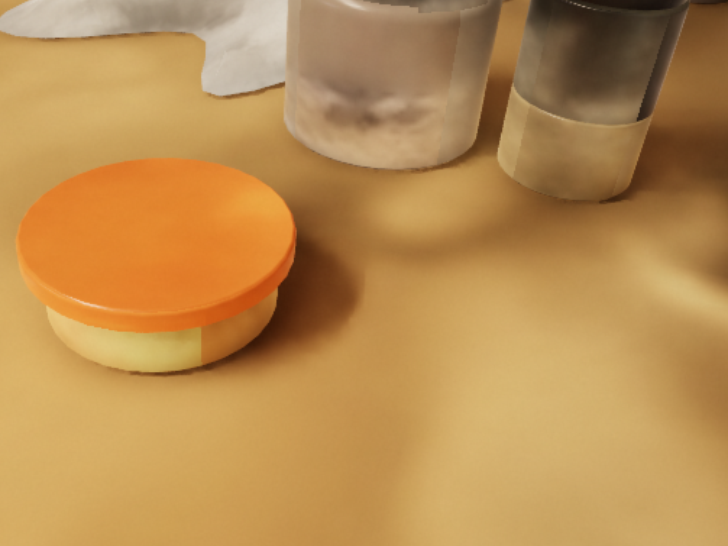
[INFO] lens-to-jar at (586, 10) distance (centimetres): 26.9
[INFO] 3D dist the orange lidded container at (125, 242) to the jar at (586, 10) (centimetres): 16.8
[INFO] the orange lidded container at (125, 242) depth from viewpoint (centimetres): 22.0
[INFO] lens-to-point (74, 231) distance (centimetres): 22.2
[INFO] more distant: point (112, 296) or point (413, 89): point (413, 89)
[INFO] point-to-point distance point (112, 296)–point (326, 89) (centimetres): 13.6
